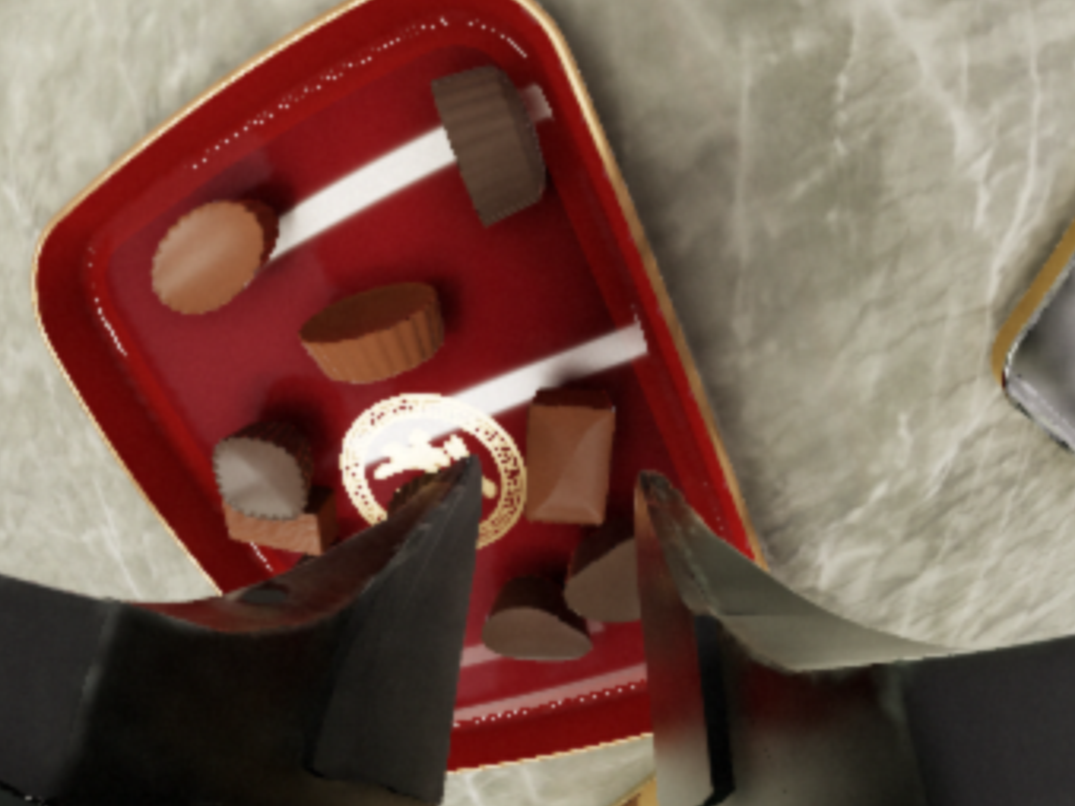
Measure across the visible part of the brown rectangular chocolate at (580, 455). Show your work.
True size: about 2.2 cm
Edges: (526, 454), (611, 457)
Apparent size = sqrt((611 - 526)^2 + (457 - 454)^2) = 85 px
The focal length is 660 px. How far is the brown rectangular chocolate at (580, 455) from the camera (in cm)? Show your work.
Depth = focal length * true size / apparent size = 660 * 2.2 / 85 = 17.1 cm
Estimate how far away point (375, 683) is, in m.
0.072
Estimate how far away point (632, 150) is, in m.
0.150
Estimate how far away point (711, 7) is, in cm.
13.5
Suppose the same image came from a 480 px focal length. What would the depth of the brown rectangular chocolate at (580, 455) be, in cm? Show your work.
Depth = focal length * true size / apparent size = 480 * 2.2 / 85 = 12.4 cm
